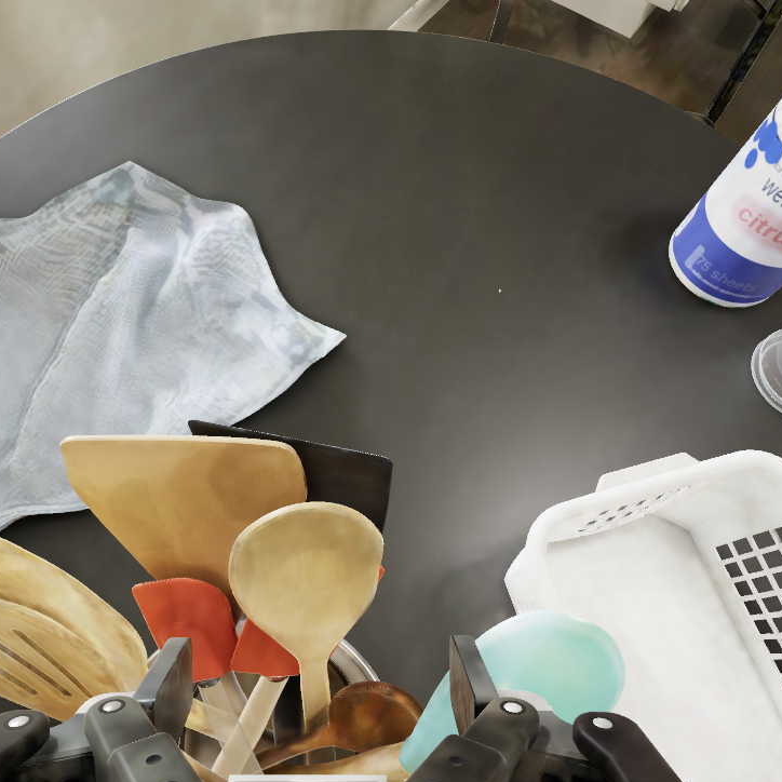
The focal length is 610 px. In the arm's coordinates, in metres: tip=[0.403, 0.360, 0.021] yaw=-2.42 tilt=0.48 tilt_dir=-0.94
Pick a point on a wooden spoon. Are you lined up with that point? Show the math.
Wooden spoon: pixel (285, 575)
Spot straight below the gripper: (320, 658)
Error right in the image ≈ -0.014 m
Error up in the image ≈ 0.030 m
Image right, in the arm's axes = (cos(yaw), sin(yaw)) = (cos(-2.42), sin(-2.42)) = (-0.751, -0.661)
Image up, in the arm's axes = (-sin(yaw), cos(yaw)) = (0.661, -0.751)
Move = error right × image right + error up × image up = -0.014 × (-0.751, -0.661) + 0.030 × (0.661, -0.751) = (0.030, -0.013) m
Goal = tip + move = (0.403, 0.360) + (0.030, -0.013) = (0.433, 0.347) m
Distance to move = √(0.030² + (-0.013)²) = 0.033 m
Lined up (within 0.02 m)? 0.033 ≥ 0.02, so no
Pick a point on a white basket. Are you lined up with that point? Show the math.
White basket: pixel (678, 657)
Spot straight below the gripper: (320, 658)
Error right in the image ≈ 0.269 m
Error up in the image ≈ 0.003 m
Image right, in the arm's axes = (cos(yaw), sin(yaw)) = (cos(-2.42), sin(-2.42)) = (-0.751, -0.661)
Image up, in the arm's axes = (-sin(yaw), cos(yaw)) = (0.661, -0.751)
Move = error right × image right + error up × image up = 0.269 × (-0.751, -0.661) + 0.003 × (0.661, -0.751) = (-0.200, -0.180) m
Goal = tip + move = (0.403, 0.360) + (-0.200, -0.180) = (0.203, 0.180) m
Distance to move = √((-0.200)² + (-0.180)²) = 0.269 m
Lined up (within 0.02 m)? 0.269 ≥ 0.02, so no
